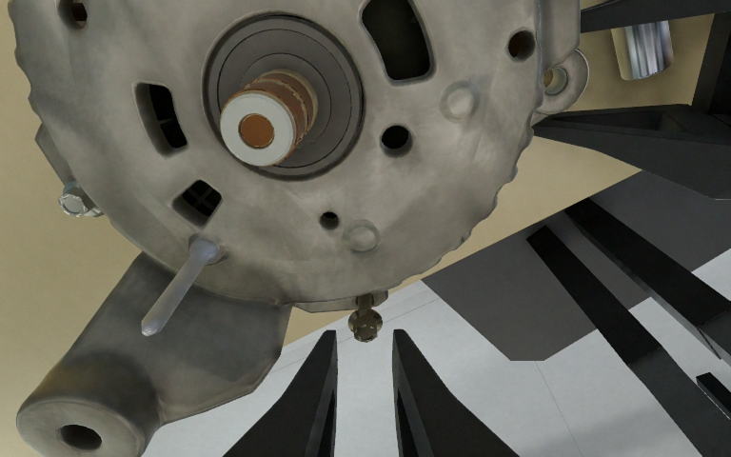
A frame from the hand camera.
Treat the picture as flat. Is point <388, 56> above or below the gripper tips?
above
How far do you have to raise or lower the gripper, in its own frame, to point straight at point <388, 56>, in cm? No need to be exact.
up: 7 cm
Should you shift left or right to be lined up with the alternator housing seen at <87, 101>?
left
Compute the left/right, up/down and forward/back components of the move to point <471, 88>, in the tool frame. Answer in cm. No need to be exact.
right: 2 cm, up: 7 cm, forward: 1 cm
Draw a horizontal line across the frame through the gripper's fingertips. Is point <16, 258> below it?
no
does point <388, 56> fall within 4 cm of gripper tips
no
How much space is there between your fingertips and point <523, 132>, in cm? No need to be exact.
7 cm
